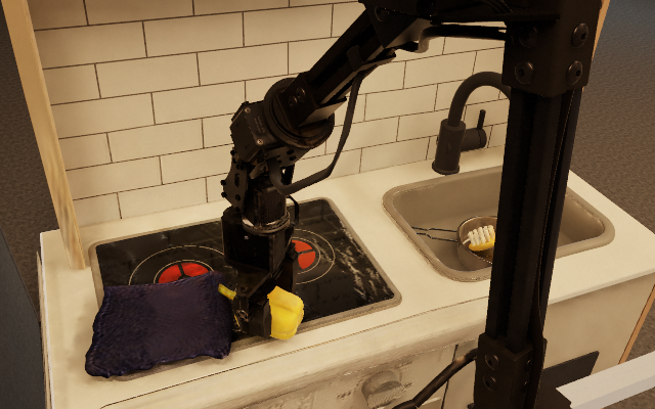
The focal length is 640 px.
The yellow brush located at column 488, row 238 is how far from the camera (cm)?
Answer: 78.8
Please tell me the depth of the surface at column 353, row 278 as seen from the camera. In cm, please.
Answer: 65.4
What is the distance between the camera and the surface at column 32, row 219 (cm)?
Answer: 181.7
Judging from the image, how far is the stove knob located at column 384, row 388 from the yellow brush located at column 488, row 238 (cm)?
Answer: 26.6
